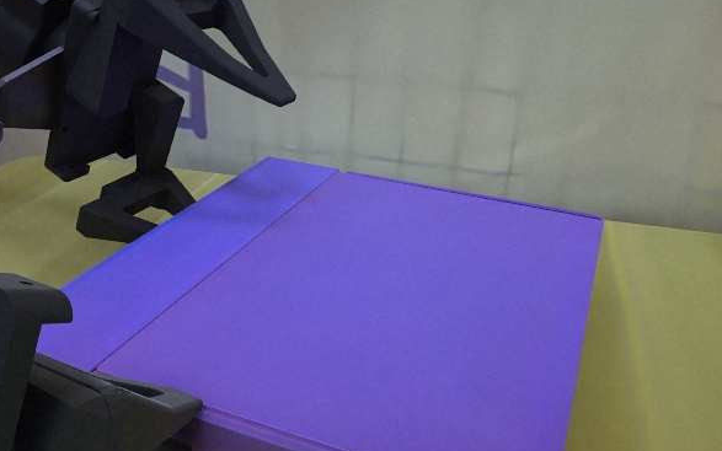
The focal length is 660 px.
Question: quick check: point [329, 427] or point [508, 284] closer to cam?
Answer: Point [329, 427]

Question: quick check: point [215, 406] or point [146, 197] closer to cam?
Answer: Point [215, 406]

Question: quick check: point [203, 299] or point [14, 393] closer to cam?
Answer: Point [14, 393]

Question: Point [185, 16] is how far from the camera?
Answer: 29.3 cm

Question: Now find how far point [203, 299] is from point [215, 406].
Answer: 6.7 cm

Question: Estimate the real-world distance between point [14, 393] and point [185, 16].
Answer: 21.4 cm

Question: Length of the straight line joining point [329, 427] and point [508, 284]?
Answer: 11.9 cm

